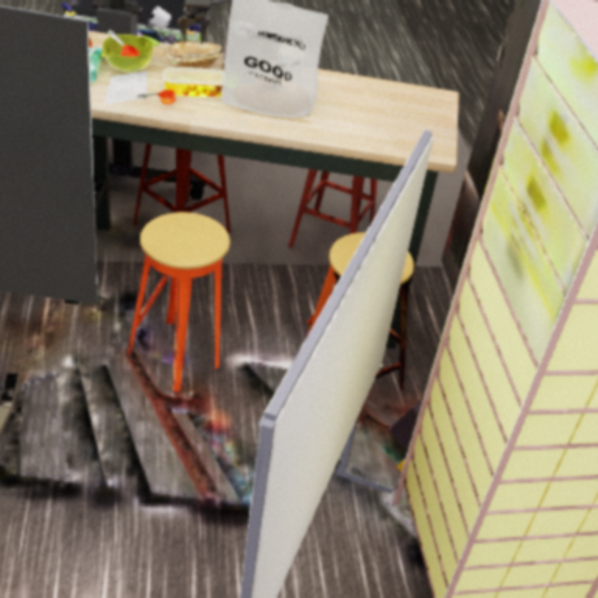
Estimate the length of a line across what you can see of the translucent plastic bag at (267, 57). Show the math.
Physical span ≈ 33.9 cm
Edges: (225, 51), (317, 65)
Span in the image = sqrt((317 - 225)^2 + (65 - 51)^2) = 93 px
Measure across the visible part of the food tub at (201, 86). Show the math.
Physical span ≈ 21.2 cm
Edges: (163, 80), (222, 84)
Span in the image = sqrt((222 - 163)^2 + (84 - 80)^2) = 59 px
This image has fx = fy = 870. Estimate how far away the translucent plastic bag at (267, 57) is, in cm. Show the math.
Depth = focal length * physical span / span in the image = 870 * 33.9 / 93 = 317.1 cm
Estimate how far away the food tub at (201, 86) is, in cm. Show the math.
Depth = focal length * physical span / span in the image = 870 * 21.2 / 59 = 312.6 cm
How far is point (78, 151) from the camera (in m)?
2.238
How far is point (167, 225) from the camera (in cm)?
314.2
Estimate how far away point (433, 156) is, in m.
3.218
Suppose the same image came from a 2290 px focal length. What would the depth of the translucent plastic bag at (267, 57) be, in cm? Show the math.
Depth = focal length * physical span / span in the image = 2290 * 33.9 / 93 = 834.7 cm
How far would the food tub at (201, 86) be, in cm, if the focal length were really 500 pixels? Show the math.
Depth = focal length * physical span / span in the image = 500 * 21.2 / 59 = 179.7 cm
